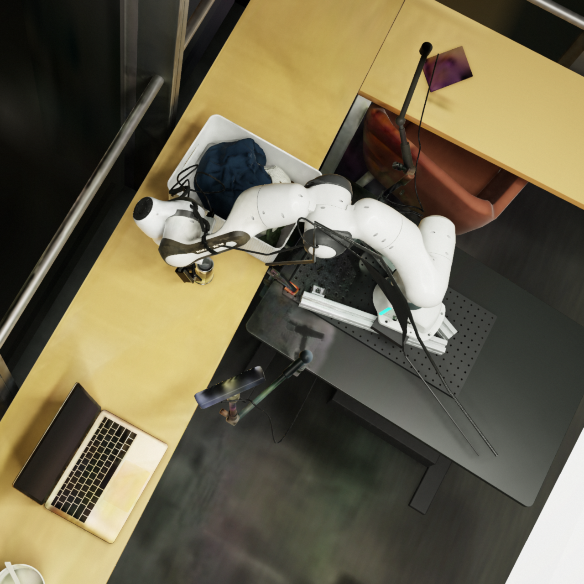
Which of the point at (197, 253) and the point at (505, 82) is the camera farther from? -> point at (505, 82)
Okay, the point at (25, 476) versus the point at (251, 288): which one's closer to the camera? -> point at (25, 476)
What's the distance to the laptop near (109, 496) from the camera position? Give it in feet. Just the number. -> 8.0
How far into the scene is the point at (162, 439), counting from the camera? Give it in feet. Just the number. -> 8.3
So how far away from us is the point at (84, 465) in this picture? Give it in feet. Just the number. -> 8.1
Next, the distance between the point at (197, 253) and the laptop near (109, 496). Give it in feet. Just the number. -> 2.3
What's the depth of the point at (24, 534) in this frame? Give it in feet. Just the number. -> 7.9
